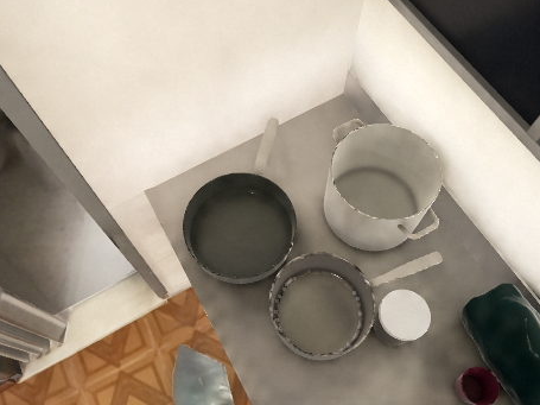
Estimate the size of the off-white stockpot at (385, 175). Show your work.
Actual span ≈ 27.2 cm
Edge pixels: (376, 250), (392, 124)
Apparent span = √((392 − 376)² + (250 − 124)²) = 127 px
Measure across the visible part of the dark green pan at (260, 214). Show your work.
Actual span ≈ 22.5 cm
Edge pixels: (221, 175), (291, 245)
Apparent span = √((291 − 221)² + (245 − 175)²) = 99 px
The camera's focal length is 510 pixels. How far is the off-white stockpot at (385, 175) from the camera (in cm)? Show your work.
Depth = focal length × actual span ÷ apparent span = 510 × 27.2 ÷ 127 = 109.2 cm
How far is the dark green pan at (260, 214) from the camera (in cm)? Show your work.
Depth = focal length × actual span ÷ apparent span = 510 × 22.5 ÷ 99 = 115.9 cm
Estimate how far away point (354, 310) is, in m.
1.087
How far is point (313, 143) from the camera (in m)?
1.275
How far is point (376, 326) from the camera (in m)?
1.033
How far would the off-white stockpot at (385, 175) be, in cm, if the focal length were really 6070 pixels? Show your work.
Depth = focal length × actual span ÷ apparent span = 6070 × 27.2 ÷ 127 = 1300.0 cm
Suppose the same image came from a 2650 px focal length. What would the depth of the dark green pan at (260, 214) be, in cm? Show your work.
Depth = focal length × actual span ÷ apparent span = 2650 × 22.5 ÷ 99 = 602.3 cm
